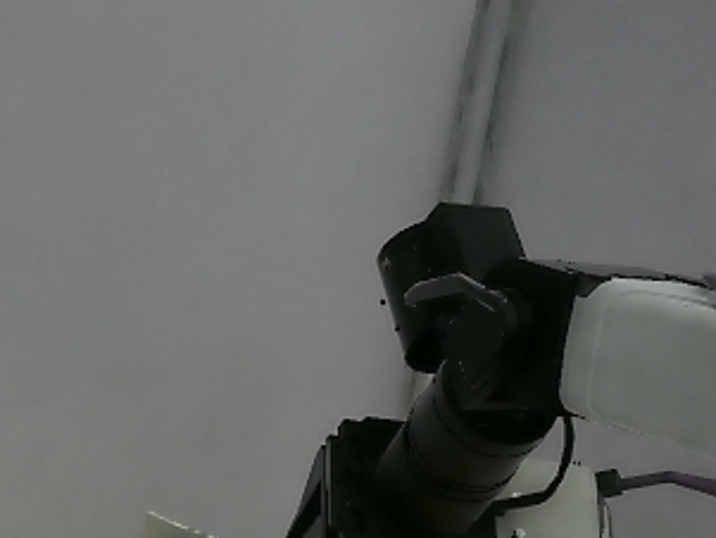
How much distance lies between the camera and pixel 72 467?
0.845 m

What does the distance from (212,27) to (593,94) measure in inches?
10.10

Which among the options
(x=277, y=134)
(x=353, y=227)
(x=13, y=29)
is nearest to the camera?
(x=13, y=29)

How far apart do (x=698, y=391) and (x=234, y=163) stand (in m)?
0.443

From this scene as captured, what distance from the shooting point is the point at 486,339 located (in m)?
0.549

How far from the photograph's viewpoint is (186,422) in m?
0.889

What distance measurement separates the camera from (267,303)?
90.3 cm

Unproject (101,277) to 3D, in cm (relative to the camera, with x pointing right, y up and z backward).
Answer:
(-15.7, -0.5, -82.2)

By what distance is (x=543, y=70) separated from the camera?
937 millimetres

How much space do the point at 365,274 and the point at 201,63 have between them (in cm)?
20.4

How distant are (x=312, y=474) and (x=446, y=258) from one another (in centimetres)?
16.0

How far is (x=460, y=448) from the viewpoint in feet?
1.987

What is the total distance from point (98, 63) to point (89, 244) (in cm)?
10.8

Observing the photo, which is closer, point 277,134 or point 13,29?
point 13,29

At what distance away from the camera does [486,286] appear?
0.576m

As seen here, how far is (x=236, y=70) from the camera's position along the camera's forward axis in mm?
841

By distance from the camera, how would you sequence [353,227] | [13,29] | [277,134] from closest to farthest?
[13,29] → [277,134] → [353,227]

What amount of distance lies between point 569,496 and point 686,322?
9.39 inches

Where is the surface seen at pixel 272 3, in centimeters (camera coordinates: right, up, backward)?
(-5.3, 16.4, -84.4)

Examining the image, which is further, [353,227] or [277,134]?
[353,227]

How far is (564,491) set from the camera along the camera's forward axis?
0.704m

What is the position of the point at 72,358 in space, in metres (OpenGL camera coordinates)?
(-0.176, -0.055, -0.825)
